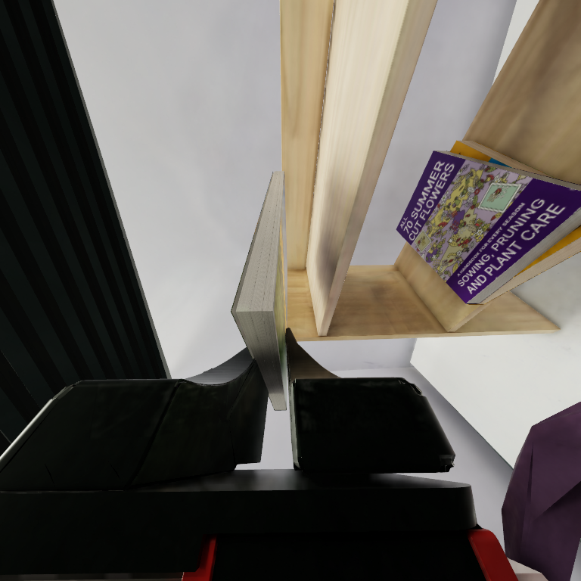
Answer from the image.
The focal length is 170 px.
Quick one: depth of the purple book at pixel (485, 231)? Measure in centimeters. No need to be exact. 20 cm
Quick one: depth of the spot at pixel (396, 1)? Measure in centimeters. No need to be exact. 8 cm
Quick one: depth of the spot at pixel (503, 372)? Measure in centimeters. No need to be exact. 38 cm
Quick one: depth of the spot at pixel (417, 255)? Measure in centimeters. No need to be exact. 35 cm
